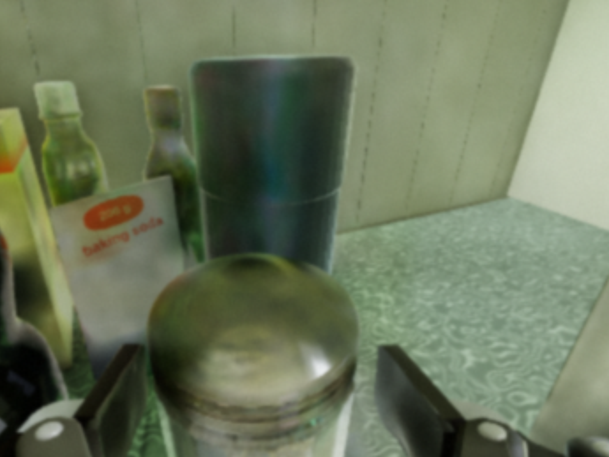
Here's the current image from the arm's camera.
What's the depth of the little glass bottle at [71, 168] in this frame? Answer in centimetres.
22 centimetres.
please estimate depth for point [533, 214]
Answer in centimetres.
55 centimetres.
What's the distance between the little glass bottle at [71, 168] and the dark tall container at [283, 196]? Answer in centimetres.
16 centimetres.
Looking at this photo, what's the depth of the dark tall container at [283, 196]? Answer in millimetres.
177 millimetres.
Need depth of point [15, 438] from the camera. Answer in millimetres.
69 millimetres.
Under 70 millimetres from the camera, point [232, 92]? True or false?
False.
